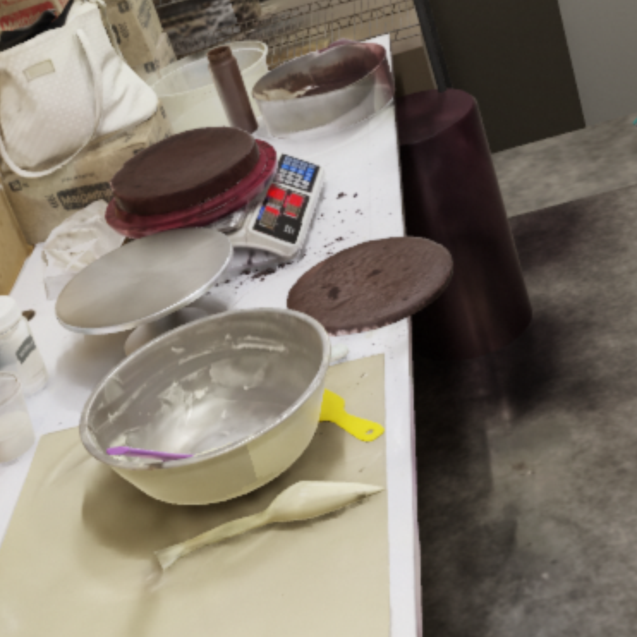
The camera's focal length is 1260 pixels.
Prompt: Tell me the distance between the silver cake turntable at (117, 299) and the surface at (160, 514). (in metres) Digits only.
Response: 0.44

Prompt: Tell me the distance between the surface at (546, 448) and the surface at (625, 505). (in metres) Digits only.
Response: 0.28

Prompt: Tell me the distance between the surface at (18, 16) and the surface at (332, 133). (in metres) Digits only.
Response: 0.71

